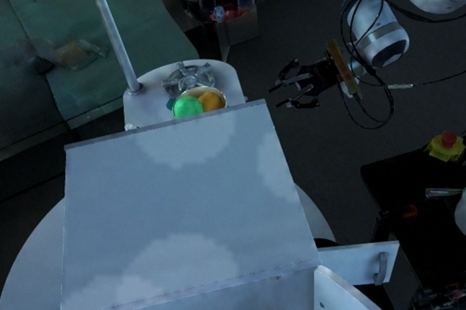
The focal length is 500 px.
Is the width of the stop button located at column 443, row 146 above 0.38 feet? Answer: no
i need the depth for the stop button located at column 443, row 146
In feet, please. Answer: 4.4 feet
